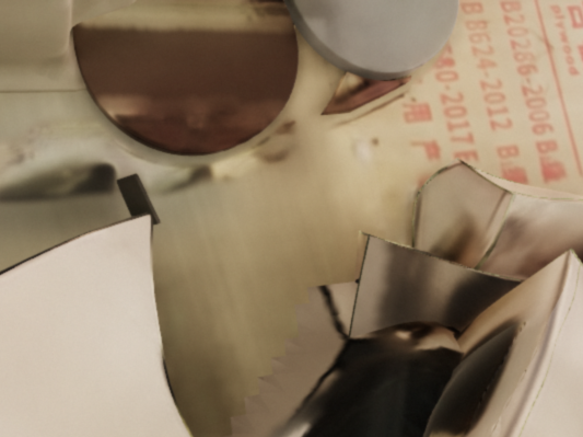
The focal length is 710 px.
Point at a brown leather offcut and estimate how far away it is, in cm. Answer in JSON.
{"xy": [356, 98], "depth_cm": 67.3}
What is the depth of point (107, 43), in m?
0.60
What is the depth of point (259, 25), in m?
0.66
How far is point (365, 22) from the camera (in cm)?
67.9
